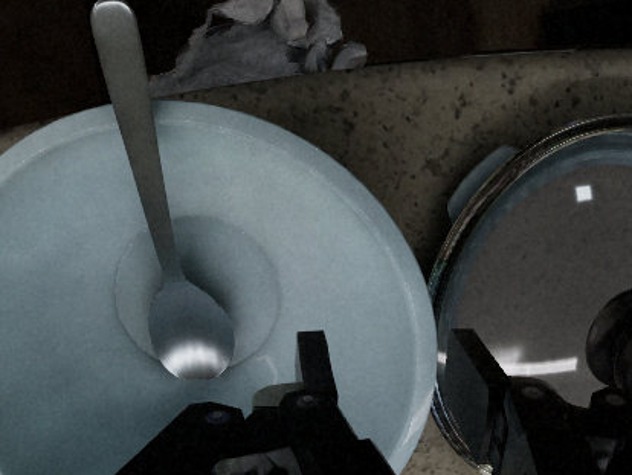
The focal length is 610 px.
Input: Estimate how far from the lens the spoon at column 205, row 341 is.
Output: 10.9 inches.
Input: Which is closer to where the photo was taken from, pixel column 370, row 153 or pixel column 306, row 437?
Output: Pixel column 306, row 437.
Input: Camera-to-pixel column 622, row 455 range?
Output: 4.9 inches.
Input: Tell me how far into the scene pixel column 400, row 264 sits, measured from the camera.
Output: 7.5 inches.
Input: What's the camera depth reading for pixel column 269, row 184?
Output: 9.3 inches.
Input: What's the camera's distance to pixel column 190, row 423?
Output: 4.4 inches.
Input: Give me the range from the camera to pixel column 390, row 242.
Output: 7.4 inches.
